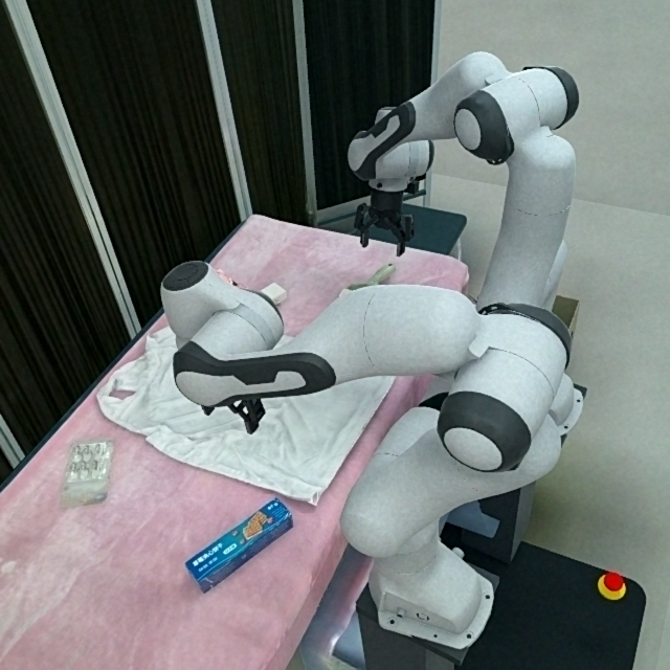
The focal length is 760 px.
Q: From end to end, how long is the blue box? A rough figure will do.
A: From one end to the other, the blue box is roughly 22 cm.
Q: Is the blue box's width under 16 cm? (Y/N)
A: Y
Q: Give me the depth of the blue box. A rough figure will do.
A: From where the picture was taken, the blue box is about 140 cm away.
